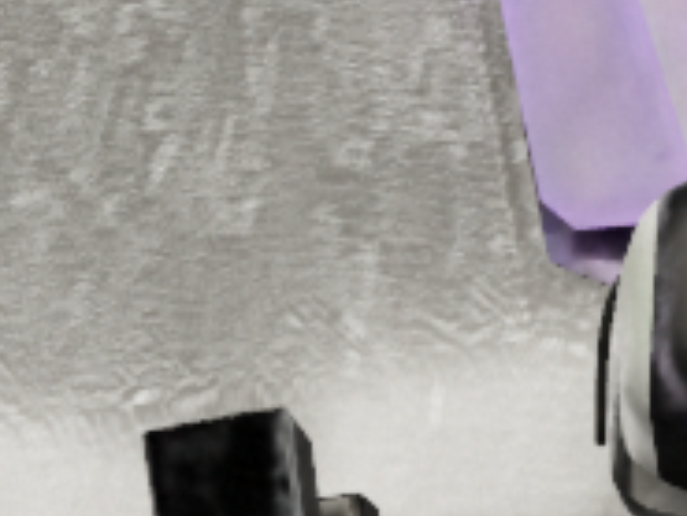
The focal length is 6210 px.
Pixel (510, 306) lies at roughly one hundred seventeen centimetres from the camera.
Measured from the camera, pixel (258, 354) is one hundred eighteen centimetres away.
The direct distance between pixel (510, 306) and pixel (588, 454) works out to four centimetres.
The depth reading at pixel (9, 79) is one hundred twenty-two centimetres.
